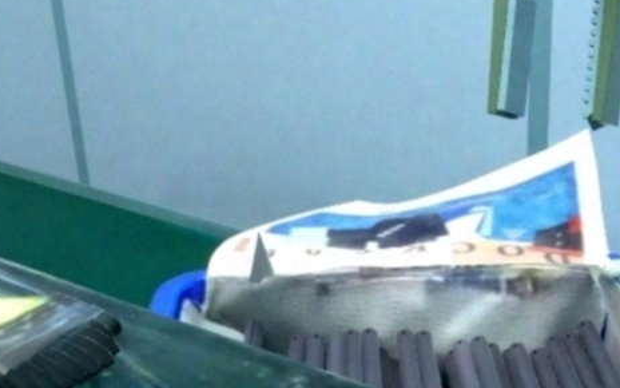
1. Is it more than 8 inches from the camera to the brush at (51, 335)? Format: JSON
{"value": true}
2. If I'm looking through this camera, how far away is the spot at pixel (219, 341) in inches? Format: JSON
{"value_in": 18.0}
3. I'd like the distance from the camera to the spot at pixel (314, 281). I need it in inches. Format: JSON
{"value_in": 34.9}
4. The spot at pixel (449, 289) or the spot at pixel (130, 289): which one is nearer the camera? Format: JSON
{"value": "spot at pixel (449, 289)"}
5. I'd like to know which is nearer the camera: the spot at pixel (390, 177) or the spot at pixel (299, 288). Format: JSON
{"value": "spot at pixel (299, 288)"}
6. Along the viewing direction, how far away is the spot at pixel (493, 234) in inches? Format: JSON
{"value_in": 37.3}
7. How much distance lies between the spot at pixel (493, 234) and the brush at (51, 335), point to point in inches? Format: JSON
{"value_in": 23.0}
